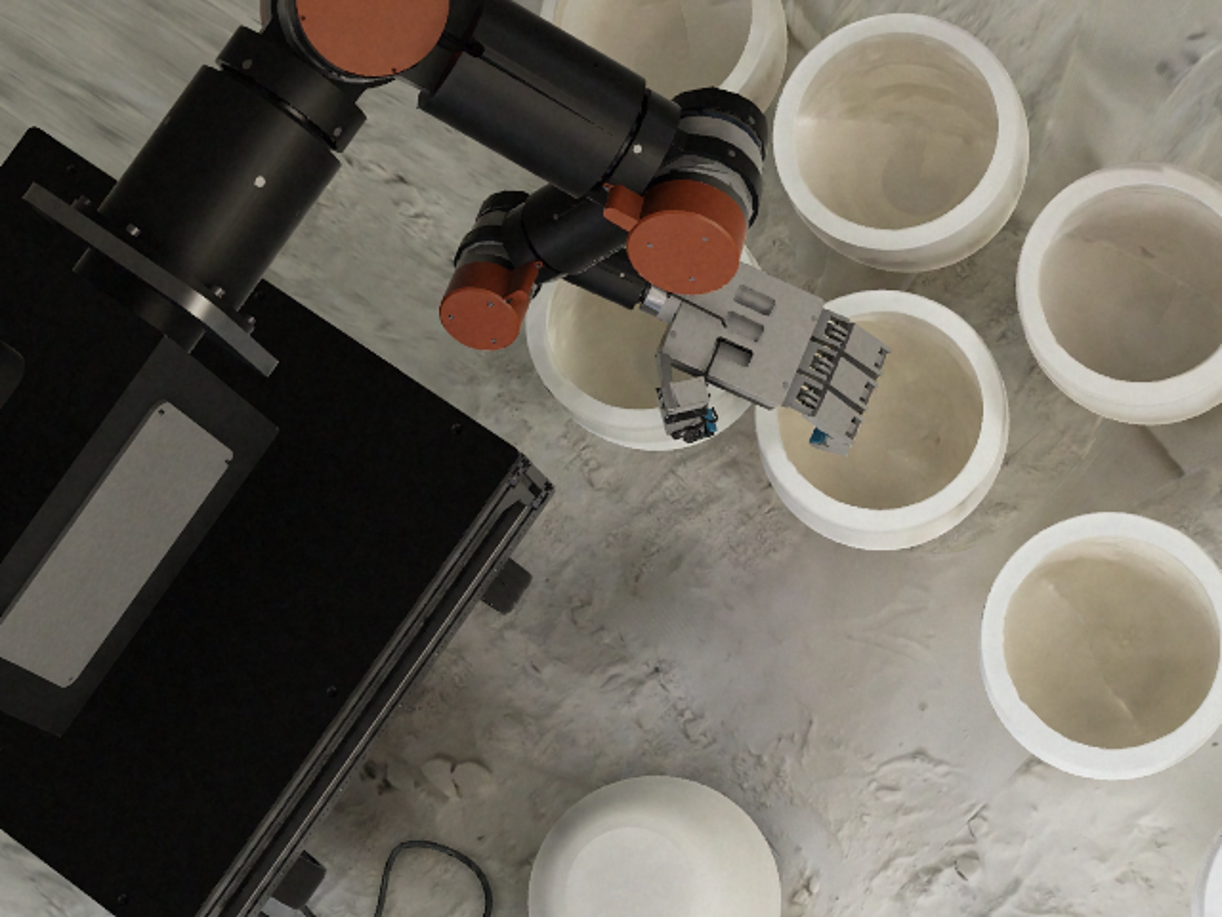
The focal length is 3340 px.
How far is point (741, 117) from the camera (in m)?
2.61
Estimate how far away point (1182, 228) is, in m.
3.05
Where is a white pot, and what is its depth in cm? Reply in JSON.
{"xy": [879, 165], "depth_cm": 319.1}
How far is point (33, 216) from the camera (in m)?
2.98
